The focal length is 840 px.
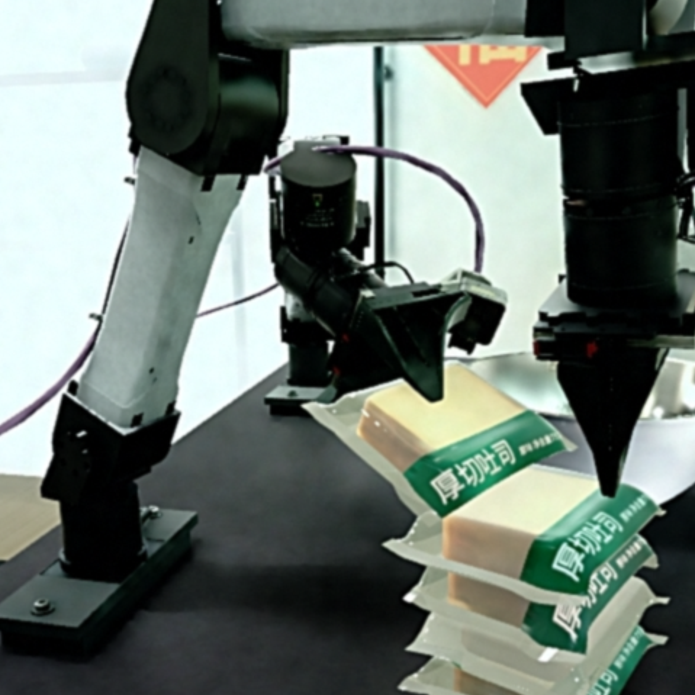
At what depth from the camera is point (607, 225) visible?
0.424 m

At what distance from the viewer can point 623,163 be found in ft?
1.348

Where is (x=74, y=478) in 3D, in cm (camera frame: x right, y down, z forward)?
(-20.1, 9.6, 60.9)

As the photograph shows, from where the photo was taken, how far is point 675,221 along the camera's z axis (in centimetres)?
43.2

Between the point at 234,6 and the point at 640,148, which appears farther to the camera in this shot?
the point at 234,6

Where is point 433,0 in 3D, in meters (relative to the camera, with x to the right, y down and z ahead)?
(0.044, -0.177, 0.439)

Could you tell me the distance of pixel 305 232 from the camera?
61.9 cm

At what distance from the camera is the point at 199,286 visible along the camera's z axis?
58.4 cm

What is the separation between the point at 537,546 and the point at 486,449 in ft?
0.237

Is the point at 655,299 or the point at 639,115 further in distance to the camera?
the point at 655,299

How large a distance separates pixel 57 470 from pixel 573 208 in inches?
16.22

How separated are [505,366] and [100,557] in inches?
19.84

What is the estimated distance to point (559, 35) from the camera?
0.407 m

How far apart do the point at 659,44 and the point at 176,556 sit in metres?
0.548

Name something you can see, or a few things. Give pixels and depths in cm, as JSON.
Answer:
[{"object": "wrapped bread pack", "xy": [473, 417], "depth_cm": 53.1}]

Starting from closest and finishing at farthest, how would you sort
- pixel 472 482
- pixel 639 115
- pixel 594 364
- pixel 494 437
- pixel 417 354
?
pixel 639 115 < pixel 594 364 < pixel 472 482 < pixel 494 437 < pixel 417 354

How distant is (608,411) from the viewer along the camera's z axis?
17.87 inches

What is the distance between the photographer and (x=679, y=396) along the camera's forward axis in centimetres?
90.1
